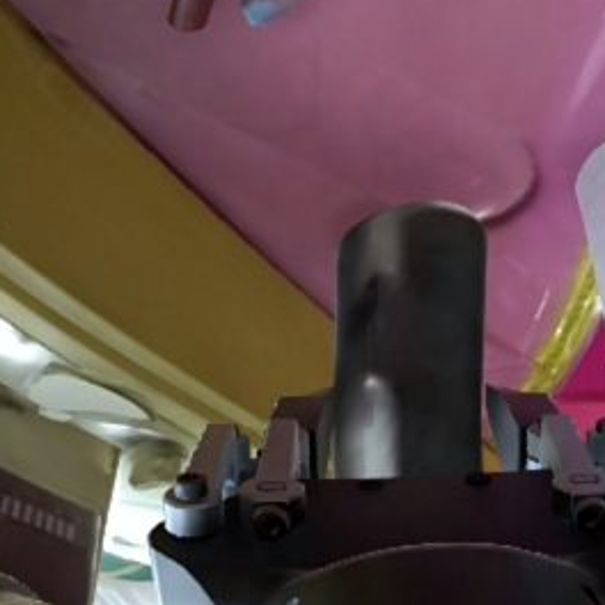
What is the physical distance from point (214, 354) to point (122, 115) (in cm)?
9.1

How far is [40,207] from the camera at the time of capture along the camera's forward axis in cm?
21.4

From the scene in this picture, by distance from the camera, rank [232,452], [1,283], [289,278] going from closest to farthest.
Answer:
[232,452]
[1,283]
[289,278]

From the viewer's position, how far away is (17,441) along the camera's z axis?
266 mm

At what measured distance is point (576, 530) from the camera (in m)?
0.113

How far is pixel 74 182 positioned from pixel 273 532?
0.149 meters

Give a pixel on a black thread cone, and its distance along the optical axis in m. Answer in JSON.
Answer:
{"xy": [441, 296], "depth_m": 0.222}

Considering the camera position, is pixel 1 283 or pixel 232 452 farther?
pixel 1 283

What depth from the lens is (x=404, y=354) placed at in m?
0.216

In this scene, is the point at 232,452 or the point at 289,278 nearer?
the point at 232,452

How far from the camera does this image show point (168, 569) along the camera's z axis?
11.6cm

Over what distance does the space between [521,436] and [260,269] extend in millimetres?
163

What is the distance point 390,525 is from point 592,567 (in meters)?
0.035

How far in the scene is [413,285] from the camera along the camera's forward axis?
0.223 meters

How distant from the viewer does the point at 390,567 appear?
0.088 meters

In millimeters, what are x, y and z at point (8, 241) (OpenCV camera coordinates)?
(-83, -14, 201)

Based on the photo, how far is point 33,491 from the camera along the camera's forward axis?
0.868 feet

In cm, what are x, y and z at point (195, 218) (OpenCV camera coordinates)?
(-4.0, -3.1, 28.0)
